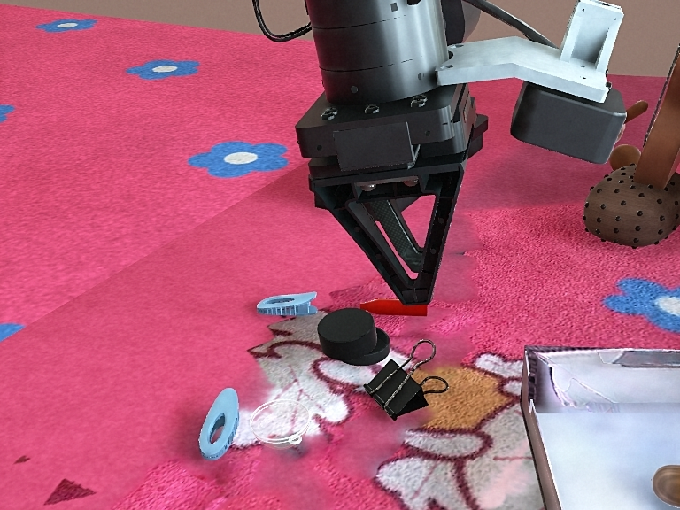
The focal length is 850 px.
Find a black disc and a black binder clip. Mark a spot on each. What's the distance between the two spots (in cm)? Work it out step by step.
Black disc: pixel (339, 333), depth ≈ 45.7 cm
Black binder clip: pixel (404, 389), depth ≈ 42.7 cm
Difference across the image ≈ 4.1 cm
Depth difference = 45.7 − 42.7 = 3.0 cm
Straight-line distance = √(difference across the image² + depth difference²) = √(4.1² + 3.0²) = 5.1 cm
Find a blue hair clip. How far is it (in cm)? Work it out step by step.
Position in the image: (302, 301)
Opposite edges: (256, 308), (309, 303)
Span in pixels = √((309 − 256)² + (308 − 303)²) = 53 px
Actual span ≈ 3.2 cm
Distance = focal length × actual span / span in pixels = 850 × 3.2 / 53 = 51.3 cm
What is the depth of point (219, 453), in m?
0.399
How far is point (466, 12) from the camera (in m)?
0.612
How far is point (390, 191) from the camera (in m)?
0.384
